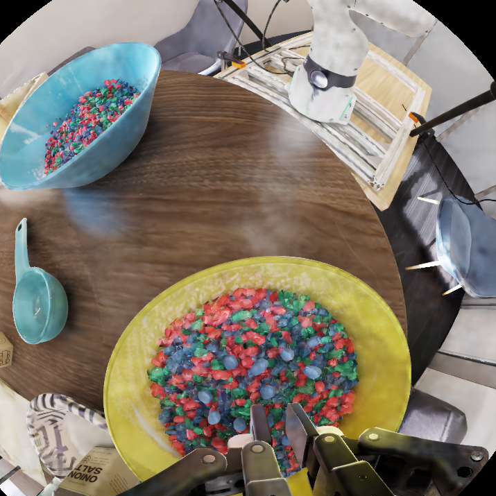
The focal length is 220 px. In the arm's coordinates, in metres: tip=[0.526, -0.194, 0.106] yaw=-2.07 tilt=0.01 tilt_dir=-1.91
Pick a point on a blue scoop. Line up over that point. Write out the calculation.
Blue scoop: at (35, 284)
Going straight down, the gripper lands at: (269, 403)
Offset right in the picture ≈ -0.204 m
Offset up in the picture ≈ 0.075 m
Picture right, in the arm's axes = (cos(yaw), sin(yaw)) = (cos(-2.07), sin(-2.07)) = (-0.479, -0.878)
Picture up, in the arm's axes = (-sin(yaw), cos(yaw)) = (0.878, -0.479)
Move = offset right · picture right + offset up · picture up = -0.204 · (-0.479, -0.878) + 0.075 · (0.878, -0.479) = (0.164, 0.143) m
Goal = tip + move = (0.526, -0.194) + (0.164, 0.143) = (0.690, -0.051) m
Distance to move = √(0.164² + 0.143²) = 0.218 m
Lined up to begin with (within 0.02 m)? 0.218 ≥ 0.02, so no
